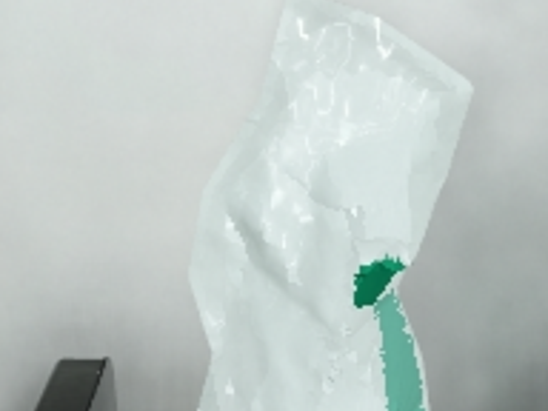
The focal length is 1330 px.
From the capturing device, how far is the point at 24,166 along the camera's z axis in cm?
16.8

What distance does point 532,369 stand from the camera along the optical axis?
17.5 cm

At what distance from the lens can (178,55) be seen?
0.162 meters

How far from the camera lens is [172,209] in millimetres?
169

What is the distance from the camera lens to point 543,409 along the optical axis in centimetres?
17.7

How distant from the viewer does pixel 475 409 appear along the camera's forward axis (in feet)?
0.583

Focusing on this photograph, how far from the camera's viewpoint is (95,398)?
0.502ft

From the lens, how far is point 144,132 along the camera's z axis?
0.166 m

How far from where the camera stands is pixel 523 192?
0.167 meters
